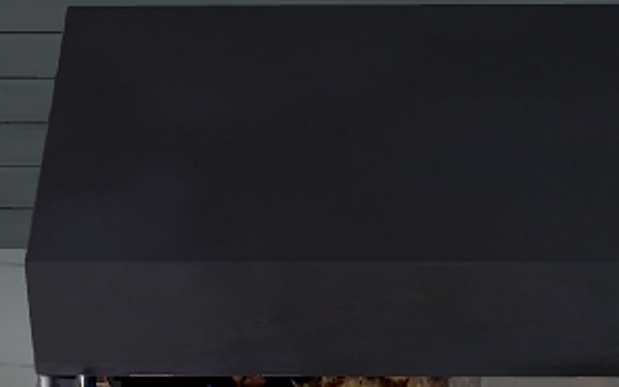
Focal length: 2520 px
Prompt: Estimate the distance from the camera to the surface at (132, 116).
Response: 8.4 ft

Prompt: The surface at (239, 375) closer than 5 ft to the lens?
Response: no

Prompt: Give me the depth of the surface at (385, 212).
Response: 8.0 ft

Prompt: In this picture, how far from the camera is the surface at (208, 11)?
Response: 9.0 ft

